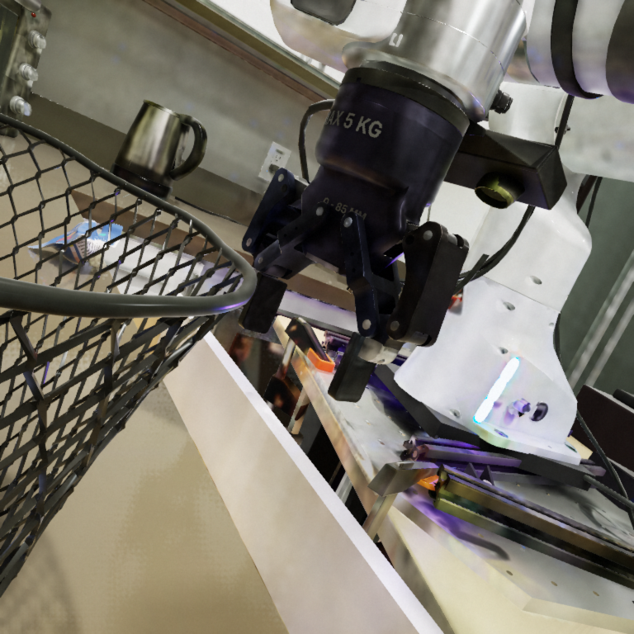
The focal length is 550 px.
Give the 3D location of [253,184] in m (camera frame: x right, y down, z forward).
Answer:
(-0.195, -0.410, 1.713)

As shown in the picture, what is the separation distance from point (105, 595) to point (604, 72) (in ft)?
1.138

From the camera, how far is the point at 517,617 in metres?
0.355

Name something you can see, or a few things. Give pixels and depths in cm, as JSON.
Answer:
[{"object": "black mesh bin", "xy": [159, 305], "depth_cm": 7.3}, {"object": "silver electric kettle", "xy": [165, 130], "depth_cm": 127.4}]

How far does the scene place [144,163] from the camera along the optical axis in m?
1.277

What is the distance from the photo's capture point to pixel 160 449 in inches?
10.27

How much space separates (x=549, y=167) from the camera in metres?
0.318

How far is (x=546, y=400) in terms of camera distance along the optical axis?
57.9 centimetres

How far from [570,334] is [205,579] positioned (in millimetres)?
1544

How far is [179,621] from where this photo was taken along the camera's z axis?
0.561 ft

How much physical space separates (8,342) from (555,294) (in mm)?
493

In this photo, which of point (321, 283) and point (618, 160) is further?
point (321, 283)

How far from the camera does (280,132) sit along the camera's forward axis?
1.691m

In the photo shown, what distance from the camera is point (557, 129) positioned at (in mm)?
459

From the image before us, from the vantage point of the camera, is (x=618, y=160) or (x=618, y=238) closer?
(x=618, y=160)

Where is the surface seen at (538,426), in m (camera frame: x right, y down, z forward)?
(0.235, 0.116, 0.589)

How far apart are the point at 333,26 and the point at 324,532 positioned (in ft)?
0.996

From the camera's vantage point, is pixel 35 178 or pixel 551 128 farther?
pixel 551 128
